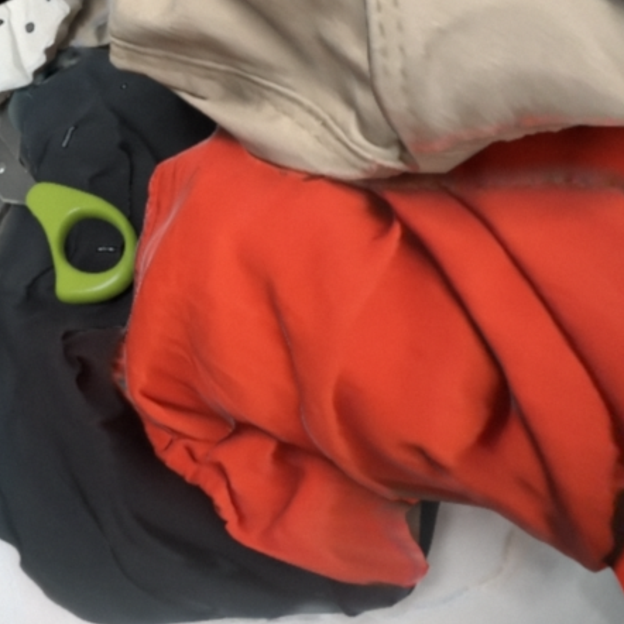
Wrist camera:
how far behind the beige garment located at (398, 23), depth-wise, is the green handled scissors located at (44, 199)? Use inches. Just the number.

5.0

Looking at this photo, what's the depth of the surface at (597, 290)? Use inches. Just the number.

4.2

Length of the straight line joining the green handled scissors located at (44, 199) and the beige garment located at (398, 23)? Use inches. Just the number.

7.0

Depth of the surface at (181, 462) from the viewer? Use inches. Just the number.

6.6

From this vantage point, how far off is the surface at (513, 468)? Use inches. Just the number.

4.9

am i right that the surface at (307, 510) is further from camera than the surface at (58, 85)
Return a boolean.

false

Can you tell how far the surface at (182, 510) is from the camera? Use inches. Just the number.

6.7

